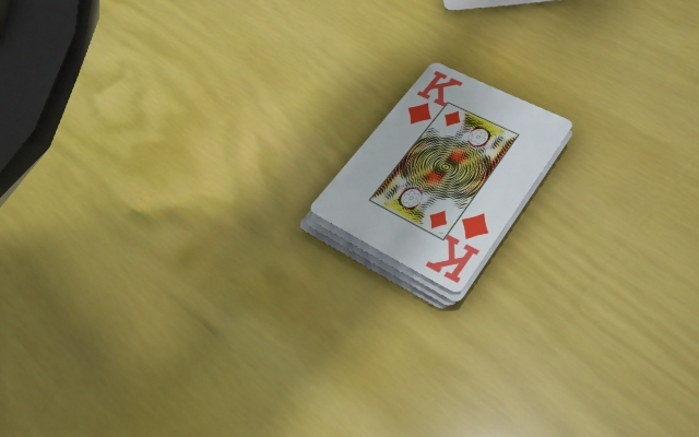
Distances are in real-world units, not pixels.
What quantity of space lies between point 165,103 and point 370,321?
0.13m

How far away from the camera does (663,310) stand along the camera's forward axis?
229 millimetres

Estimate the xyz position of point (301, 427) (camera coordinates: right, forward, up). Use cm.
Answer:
(-1.5, 21.5, -6.5)

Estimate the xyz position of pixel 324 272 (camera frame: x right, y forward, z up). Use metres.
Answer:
(-0.009, 0.244, -0.019)

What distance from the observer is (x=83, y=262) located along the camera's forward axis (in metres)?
0.25

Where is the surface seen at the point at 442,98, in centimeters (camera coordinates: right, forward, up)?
(3.7, 27.3, 4.7)

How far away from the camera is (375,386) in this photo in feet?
0.72

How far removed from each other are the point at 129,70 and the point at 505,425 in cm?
21.3

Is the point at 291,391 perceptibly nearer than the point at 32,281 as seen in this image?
Yes

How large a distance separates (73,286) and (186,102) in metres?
0.09

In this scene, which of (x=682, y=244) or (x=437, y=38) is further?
(x=437, y=38)

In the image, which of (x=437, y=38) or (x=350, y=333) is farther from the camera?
(x=437, y=38)

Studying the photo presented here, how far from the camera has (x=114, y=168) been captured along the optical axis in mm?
275

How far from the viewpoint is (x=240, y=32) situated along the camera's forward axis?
0.31 meters

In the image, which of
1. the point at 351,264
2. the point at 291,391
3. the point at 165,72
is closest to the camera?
the point at 291,391

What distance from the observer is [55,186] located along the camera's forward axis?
0.27 m

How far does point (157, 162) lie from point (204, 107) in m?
0.03

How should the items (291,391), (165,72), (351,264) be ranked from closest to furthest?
(291,391)
(351,264)
(165,72)

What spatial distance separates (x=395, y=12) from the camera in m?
0.31

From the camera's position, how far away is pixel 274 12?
0.32 meters

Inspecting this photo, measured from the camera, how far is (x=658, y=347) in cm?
22.2

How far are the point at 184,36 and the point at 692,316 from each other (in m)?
0.23

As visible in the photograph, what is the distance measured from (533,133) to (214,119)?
12.7cm
